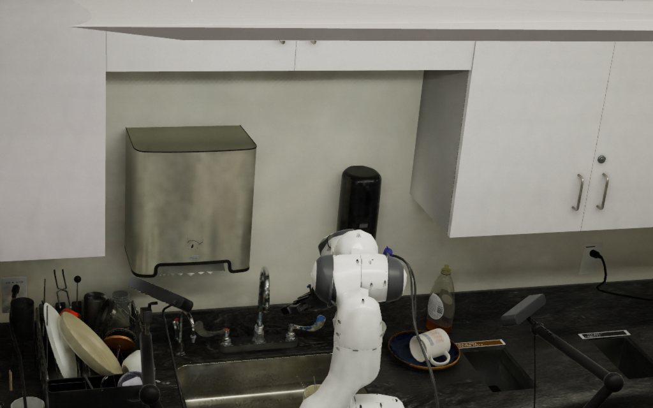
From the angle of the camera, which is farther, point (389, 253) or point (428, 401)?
point (428, 401)

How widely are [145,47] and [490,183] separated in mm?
1039

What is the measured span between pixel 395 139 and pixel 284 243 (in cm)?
45.5

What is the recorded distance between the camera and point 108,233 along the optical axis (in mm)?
3213

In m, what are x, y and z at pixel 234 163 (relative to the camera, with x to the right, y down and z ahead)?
(-0.248, -0.109, 3.023)

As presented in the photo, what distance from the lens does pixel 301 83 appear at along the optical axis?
10.502ft

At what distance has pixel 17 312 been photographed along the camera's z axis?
3.051 meters

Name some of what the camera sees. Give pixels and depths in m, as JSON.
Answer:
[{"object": "wall cupboard door", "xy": [541, 108], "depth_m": 3.079}, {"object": "soap bottle", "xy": [437, 303], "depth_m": 3.544}, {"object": "large cream plate", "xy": [82, 334], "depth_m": 3.046}]

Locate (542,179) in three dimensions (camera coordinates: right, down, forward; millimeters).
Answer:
(610, -69, 3173)

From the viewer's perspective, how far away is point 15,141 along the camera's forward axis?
8.871 feet

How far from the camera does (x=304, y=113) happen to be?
324.0cm

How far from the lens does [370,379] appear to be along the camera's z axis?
2541 mm

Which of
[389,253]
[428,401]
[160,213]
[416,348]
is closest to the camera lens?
[389,253]

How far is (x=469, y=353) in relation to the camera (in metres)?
3.526

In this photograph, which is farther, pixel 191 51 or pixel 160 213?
pixel 160 213

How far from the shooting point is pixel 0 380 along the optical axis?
10.300 feet

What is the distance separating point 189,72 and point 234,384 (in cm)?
95.6

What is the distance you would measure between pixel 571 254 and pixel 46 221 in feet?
5.805
